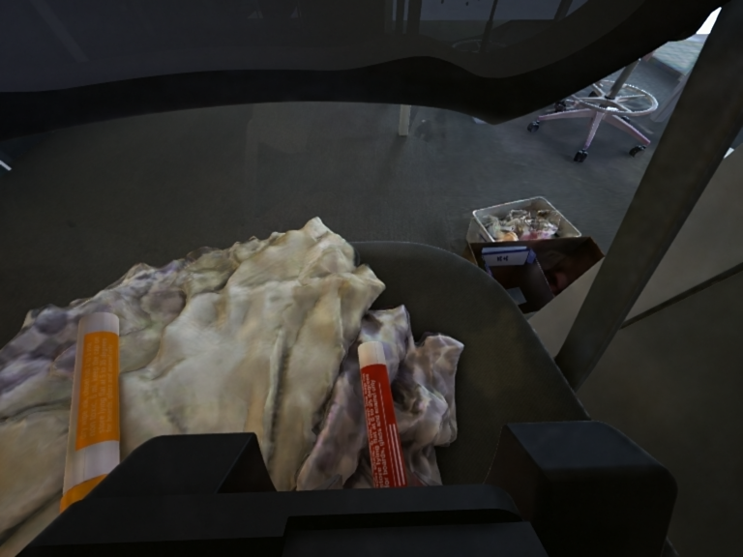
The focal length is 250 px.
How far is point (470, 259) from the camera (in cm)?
92.0
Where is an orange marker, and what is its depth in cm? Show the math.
Pixel: (90, 401)
Opposite edges: (90, 479), (106, 312)
Size in the image = √((106 − 90)² + (479 − 312)²) = 168 px
Real size ≈ 8.9 cm
Distance from the camera = focal length × real size / size in the image = 250 × 8.9 / 168 = 13.2 cm
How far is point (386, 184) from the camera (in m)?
1.536
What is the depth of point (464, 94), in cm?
17.5
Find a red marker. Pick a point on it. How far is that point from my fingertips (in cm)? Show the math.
Where the fingertips would meet: pixel (376, 480), depth ≈ 13.0 cm
Red marker: pixel (382, 471), depth ≈ 12.5 cm
Forward = object depth − fingertip depth = 12.5 − 13.0 = -0.5 cm
Right of the fingertips ≈ 0.3 cm
Down from the fingertips ≈ -0.9 cm
Total distance = √(forward² + right² + down²) = √((-0.5)² + 0.3² + (-0.9)²) = 1.1 cm
